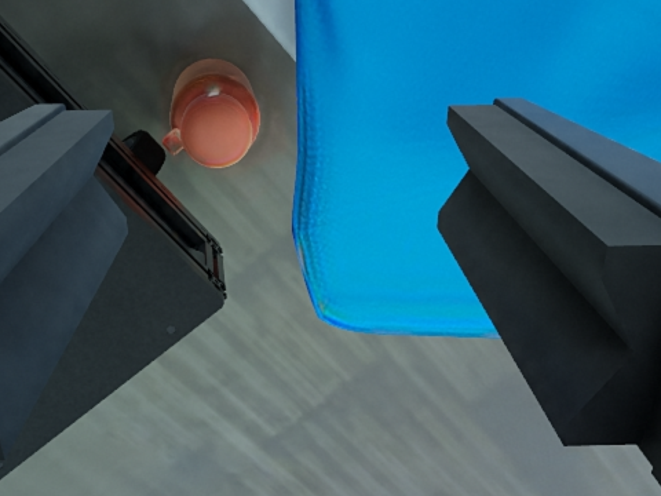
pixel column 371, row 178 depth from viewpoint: 24.1 cm
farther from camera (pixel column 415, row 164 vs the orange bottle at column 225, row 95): The orange bottle at column 225, row 95
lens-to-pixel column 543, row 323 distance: 7.2 cm
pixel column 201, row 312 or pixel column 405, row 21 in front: Pixel column 405, row 21
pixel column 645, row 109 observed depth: 23.4 cm
